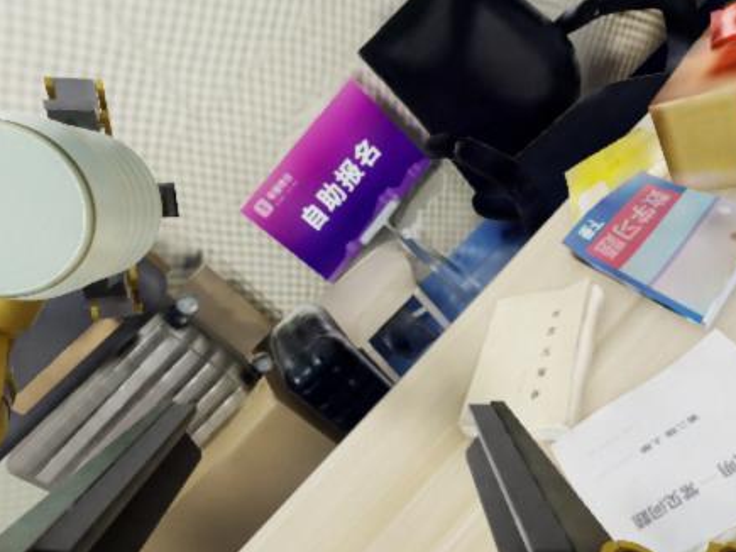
How far to the side of the end effector does the mint green cup located at (63, 222) lie? Answer in centimeters. Digits only. Positive means right.

-10.1

How far to the side of the end effector does the spot at (721, 380) lie? Answer in centimeters. Digits only. Positive means right.

31.1

Would the gripper still be short of the spot at (721, 380) after advancing 13 centimeters in the direction it points?

Yep

